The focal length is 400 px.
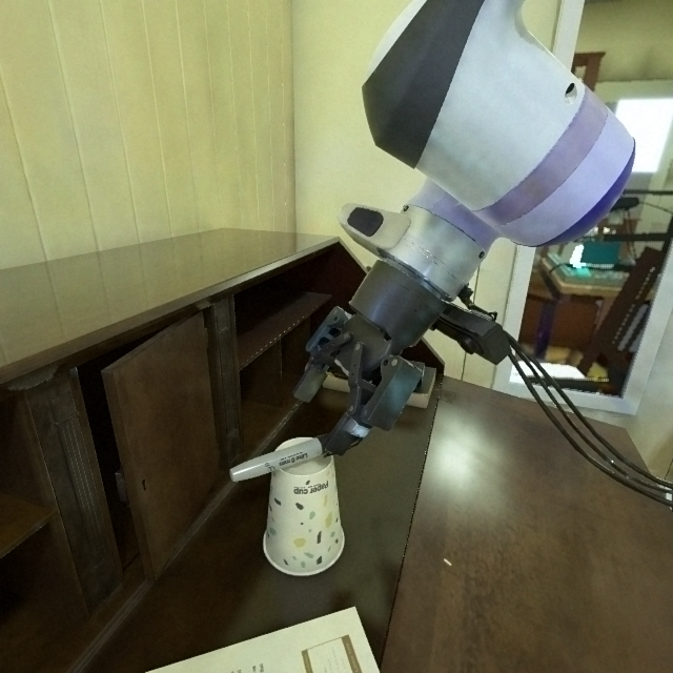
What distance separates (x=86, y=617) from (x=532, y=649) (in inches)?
15.35

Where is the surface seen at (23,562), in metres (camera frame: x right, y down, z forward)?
(-0.266, 0.191, 0.341)

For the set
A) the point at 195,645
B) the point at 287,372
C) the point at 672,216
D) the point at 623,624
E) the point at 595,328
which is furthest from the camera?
the point at 595,328

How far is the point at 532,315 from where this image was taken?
1.12m

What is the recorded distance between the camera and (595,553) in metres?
0.46

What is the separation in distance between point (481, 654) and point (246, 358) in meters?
0.40

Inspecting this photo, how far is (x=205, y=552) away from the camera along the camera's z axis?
41.8 cm

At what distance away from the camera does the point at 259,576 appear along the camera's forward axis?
0.40 m

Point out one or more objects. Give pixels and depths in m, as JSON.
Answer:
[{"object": "white speckled cup", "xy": [296, 533], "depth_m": 0.385}, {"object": "wooden cabinet door", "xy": [147, 419], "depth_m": 0.350}, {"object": "marker pen", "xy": [306, 448], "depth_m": 0.381}]

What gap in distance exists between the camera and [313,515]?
38.1cm

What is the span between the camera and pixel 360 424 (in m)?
0.33

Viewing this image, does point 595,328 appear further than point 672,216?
Yes

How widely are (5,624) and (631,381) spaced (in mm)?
1319

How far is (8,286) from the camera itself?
40.9cm

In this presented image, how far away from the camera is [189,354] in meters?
0.42

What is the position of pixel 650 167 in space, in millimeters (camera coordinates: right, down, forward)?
(721, -388, 923)

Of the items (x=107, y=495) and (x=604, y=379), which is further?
(x=604, y=379)

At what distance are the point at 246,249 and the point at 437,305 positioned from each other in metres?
0.39
